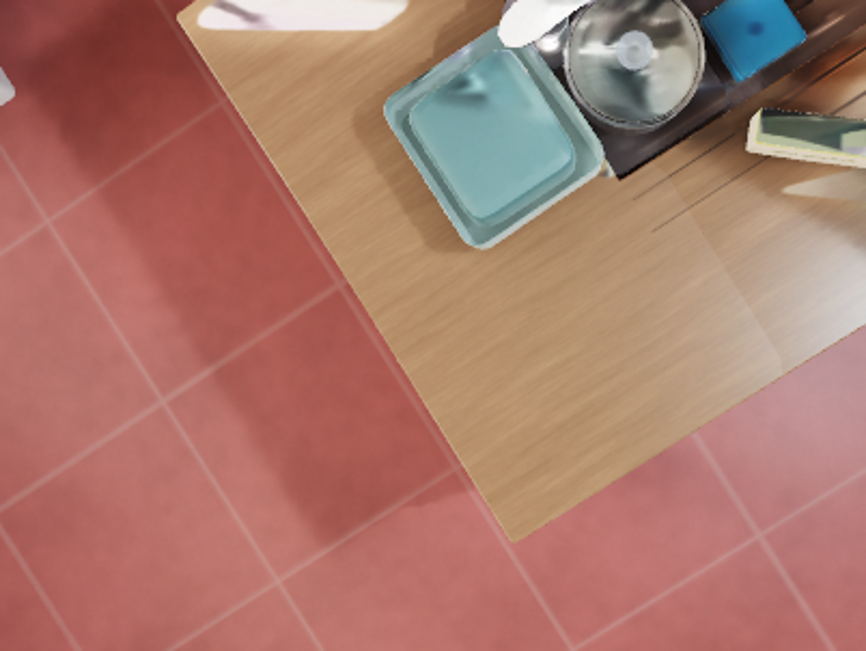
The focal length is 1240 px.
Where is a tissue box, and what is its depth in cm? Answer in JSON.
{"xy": [849, 139], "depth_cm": 143.9}
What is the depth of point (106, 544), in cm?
233.9
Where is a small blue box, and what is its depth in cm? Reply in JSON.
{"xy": [763, 29], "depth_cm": 150.8}
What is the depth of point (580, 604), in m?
2.27
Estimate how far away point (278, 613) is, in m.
2.32
